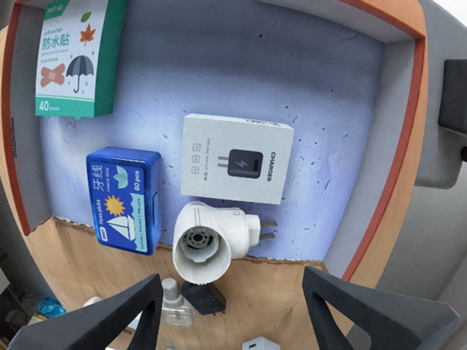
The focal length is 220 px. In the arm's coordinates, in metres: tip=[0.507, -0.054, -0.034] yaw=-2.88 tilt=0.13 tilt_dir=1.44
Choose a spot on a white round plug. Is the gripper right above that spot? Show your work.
White round plug: at (199, 259)
Going straight down, the gripper lands at: (233, 227)
Error right in the picture ≈ -0.025 m
Error up in the picture ≈ -0.025 m
Picture right, in the arm's axes = (cos(yaw), sin(yaw)) = (cos(-2.88), sin(-2.88)) = (-0.966, -0.259)
Picture up, in the arm's axes = (-sin(yaw), cos(yaw)) = (0.259, -0.966)
Move = error right × picture right + error up × picture up = -0.025 × (-0.966, -0.259) + (-0.025) × (0.259, -0.966) = (0.018, 0.031) m
Goal = tip + move = (0.507, -0.054) + (0.018, 0.031) = (0.525, -0.023) m
Length of the move = √(0.018² + 0.031²) = 0.036 m
Lined up (within 0.02 m)? 0.036 ≥ 0.02, so no
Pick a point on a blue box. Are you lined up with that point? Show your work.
Blue box: at (120, 207)
Going straight down, the gripper lands at: (233, 227)
Error right in the picture ≈ -0.086 m
Error up in the picture ≈ 0.013 m
Picture right, in the arm's axes = (cos(yaw), sin(yaw)) = (cos(-2.88), sin(-2.88)) = (-0.966, -0.259)
Picture up, in the arm's axes = (-sin(yaw), cos(yaw)) = (0.259, -0.966)
Move = error right × picture right + error up × picture up = -0.086 × (-0.966, -0.259) + 0.013 × (0.259, -0.966) = (0.086, 0.010) m
Goal = tip + move = (0.507, -0.054) + (0.086, 0.010) = (0.593, -0.044) m
Length of the move = √(0.086² + 0.010²) = 0.087 m
Lined up (within 0.02 m)? 0.087 ≥ 0.02, so no
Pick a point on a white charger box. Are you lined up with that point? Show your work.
White charger box: at (225, 157)
Going straight down, the gripper lands at: (233, 227)
Error right in the picture ≈ -0.003 m
Error up in the picture ≈ 0.047 m
Picture right, in the arm's axes = (cos(yaw), sin(yaw)) = (cos(-2.88), sin(-2.88)) = (-0.966, -0.259)
Picture up, in the arm's axes = (-sin(yaw), cos(yaw)) = (0.259, -0.966)
Move = error right × picture right + error up × picture up = -0.003 × (-0.966, -0.259) + 0.047 × (0.259, -0.966) = (0.015, -0.045) m
Goal = tip + move = (0.507, -0.054) + (0.015, -0.045) = (0.522, -0.099) m
Length of the move = √(0.015² + (-0.045)²) = 0.047 m
Lined up (within 0.02 m)? 0.047 ≥ 0.02, so no
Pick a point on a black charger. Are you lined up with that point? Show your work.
Black charger: at (206, 302)
Going straight down, the gripper lands at: (233, 227)
Error right in the picture ≈ -0.031 m
Error up in the picture ≈ -0.112 m
Picture right, in the arm's axes = (cos(yaw), sin(yaw)) = (cos(-2.88), sin(-2.88)) = (-0.966, -0.259)
Picture up, in the arm's axes = (-sin(yaw), cos(yaw)) = (0.259, -0.966)
Move = error right × picture right + error up × picture up = -0.031 × (-0.966, -0.259) + (-0.112) × (0.259, -0.966) = (0.001, 0.116) m
Goal = tip + move = (0.507, -0.054) + (0.001, 0.116) = (0.508, 0.062) m
Length of the move = √(0.001² + 0.116²) = 0.116 m
Lined up (within 0.02 m)? 0.116 ≥ 0.02, so no
